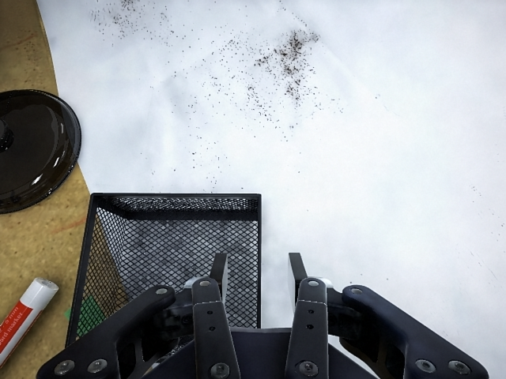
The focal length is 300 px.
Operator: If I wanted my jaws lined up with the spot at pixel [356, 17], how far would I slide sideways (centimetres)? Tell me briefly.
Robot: 10.6 centimetres to the right.
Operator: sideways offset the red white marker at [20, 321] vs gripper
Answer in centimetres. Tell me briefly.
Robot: Should be 17.1 centimetres to the left.
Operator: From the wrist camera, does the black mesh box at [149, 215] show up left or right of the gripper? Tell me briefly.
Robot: That's left.
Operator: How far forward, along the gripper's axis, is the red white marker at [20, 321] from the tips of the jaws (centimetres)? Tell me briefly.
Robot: 1.9 centimetres forward.
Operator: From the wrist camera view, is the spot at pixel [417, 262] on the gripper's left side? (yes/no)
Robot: no
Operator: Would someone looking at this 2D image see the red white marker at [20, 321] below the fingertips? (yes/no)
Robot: Yes.
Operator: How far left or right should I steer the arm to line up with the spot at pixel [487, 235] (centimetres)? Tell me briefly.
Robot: For the spot at pixel [487, 235]: 19.1 centimetres to the right.
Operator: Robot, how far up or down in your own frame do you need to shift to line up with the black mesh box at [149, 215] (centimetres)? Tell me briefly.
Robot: It's 1.4 centimetres up.
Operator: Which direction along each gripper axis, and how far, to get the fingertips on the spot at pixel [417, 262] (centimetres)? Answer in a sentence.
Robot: The gripper should go 12.9 centimetres to the right, 2.1 centimetres down and 5.2 centimetres forward.
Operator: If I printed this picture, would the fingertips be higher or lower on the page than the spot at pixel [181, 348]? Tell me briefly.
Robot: In the picture, the fingertips appear higher than the spot at pixel [181, 348].
